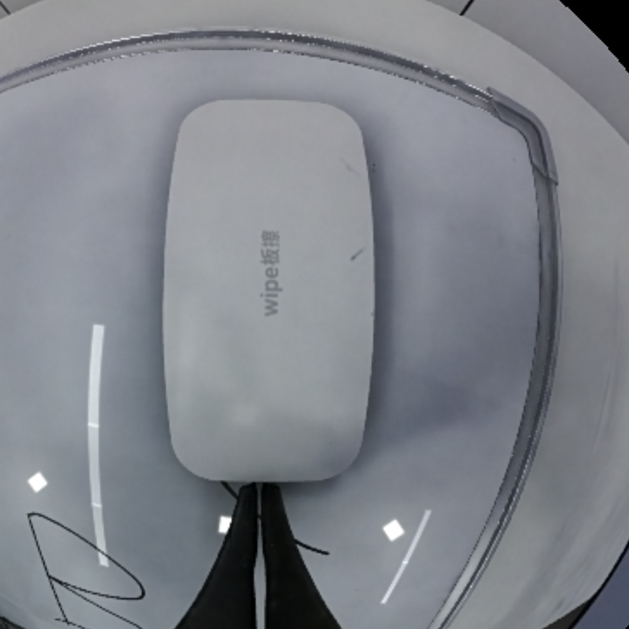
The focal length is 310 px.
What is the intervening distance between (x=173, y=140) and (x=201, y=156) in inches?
1.63

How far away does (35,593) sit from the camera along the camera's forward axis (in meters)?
0.082

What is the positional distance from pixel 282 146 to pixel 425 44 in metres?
0.167

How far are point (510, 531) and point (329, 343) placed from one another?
0.207 meters

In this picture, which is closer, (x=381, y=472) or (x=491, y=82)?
(x=381, y=472)

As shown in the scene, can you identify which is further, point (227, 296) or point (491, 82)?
point (491, 82)

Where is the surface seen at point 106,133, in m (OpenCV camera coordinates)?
(-0.087, -0.084, 0.101)

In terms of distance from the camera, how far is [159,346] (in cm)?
10.5

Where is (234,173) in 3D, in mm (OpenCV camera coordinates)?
(-22, -41, 82)

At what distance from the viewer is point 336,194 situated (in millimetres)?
87

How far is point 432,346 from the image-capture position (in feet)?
0.406

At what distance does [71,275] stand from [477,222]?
17.7 cm

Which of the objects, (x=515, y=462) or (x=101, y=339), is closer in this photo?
(x=101, y=339)

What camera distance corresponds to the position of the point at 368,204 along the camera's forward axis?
90 mm

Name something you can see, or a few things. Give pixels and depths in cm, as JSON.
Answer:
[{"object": "white eraser", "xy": [247, 222], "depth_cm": 8.1}]

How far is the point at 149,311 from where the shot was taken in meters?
0.105

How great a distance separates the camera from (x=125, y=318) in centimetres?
10.3

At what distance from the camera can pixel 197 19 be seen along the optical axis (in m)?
0.122
